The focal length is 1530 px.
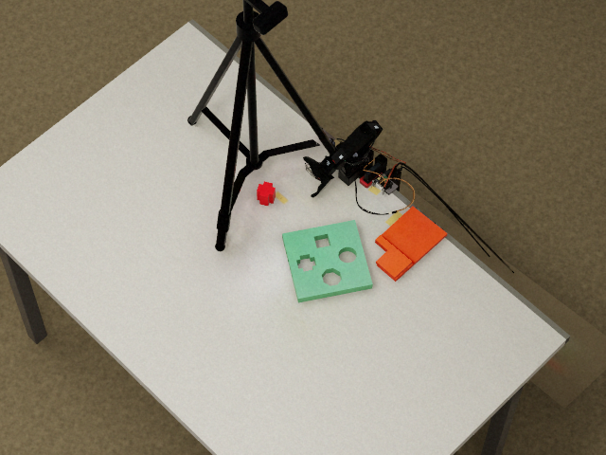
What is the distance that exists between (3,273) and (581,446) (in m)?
1.667

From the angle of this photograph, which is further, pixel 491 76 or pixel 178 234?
pixel 491 76

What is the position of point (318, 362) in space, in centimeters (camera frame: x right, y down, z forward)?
(3.5, 29.8, 339.3)

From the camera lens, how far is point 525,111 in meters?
4.603

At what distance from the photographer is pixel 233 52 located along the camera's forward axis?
3235 mm

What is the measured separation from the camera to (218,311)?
11.331 feet

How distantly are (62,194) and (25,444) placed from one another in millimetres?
821

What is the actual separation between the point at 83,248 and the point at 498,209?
4.604ft

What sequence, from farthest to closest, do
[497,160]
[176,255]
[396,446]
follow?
1. [497,160]
2. [176,255]
3. [396,446]

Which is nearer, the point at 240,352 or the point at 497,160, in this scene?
the point at 240,352

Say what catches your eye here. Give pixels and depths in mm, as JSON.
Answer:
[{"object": "green board", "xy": [351, 278], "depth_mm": 3472}, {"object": "orange stepped block", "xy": [400, 257], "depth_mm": 3503}, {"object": "red cross block", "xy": [267, 195], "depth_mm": 3554}]

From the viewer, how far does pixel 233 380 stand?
11.057ft

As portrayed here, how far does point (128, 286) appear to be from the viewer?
3483mm

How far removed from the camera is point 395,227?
11.643ft

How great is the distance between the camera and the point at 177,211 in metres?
3.581

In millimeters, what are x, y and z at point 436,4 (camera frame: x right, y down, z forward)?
(419, -698, 4800)

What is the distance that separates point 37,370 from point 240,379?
0.997m

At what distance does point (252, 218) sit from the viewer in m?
3.573
